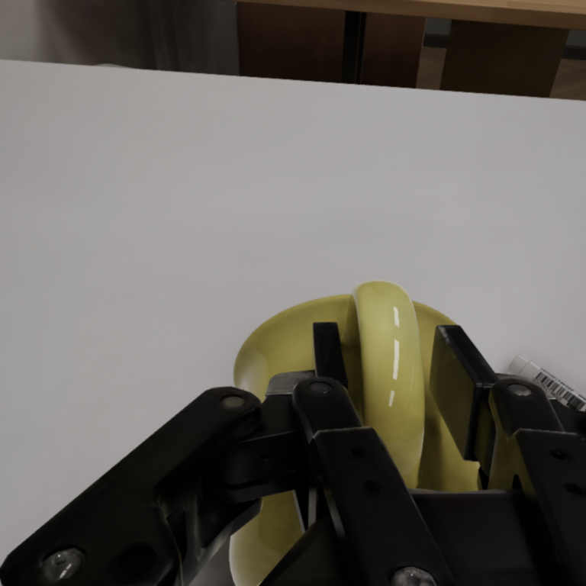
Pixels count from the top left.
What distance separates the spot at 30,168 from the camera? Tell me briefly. 451 millimetres.
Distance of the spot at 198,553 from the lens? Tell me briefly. It's roughly 109 millimetres from the lens.
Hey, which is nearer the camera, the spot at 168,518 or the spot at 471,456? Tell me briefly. The spot at 168,518, it seems.
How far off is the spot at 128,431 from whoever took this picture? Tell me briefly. 273 millimetres or so.
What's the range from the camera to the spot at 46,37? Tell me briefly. Estimated at 1234 millimetres.
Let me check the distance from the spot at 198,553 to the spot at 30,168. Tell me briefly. roughly 415 millimetres
